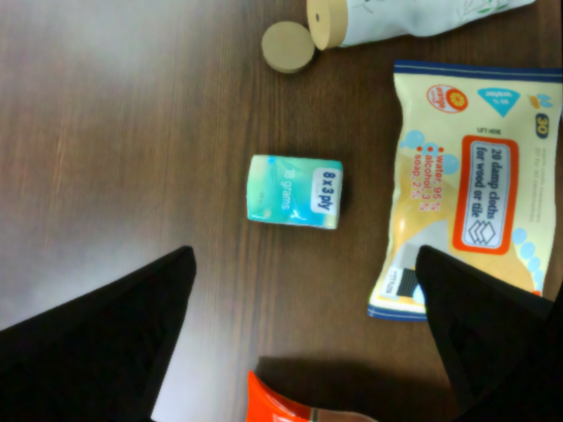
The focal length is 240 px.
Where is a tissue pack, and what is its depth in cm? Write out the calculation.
Position in the image: (293, 188)
Edges: (247, 187), (340, 195)
Size in the image = √((340 - 247)² + (195 - 187)²) = 93 px
True size ≈ 7.4 cm
Depth = focal length × true size / size in the image = 240 × 7.4 / 93 = 19.1 cm
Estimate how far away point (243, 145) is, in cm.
21.8
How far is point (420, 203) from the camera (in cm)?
17.4
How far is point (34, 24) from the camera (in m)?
0.23
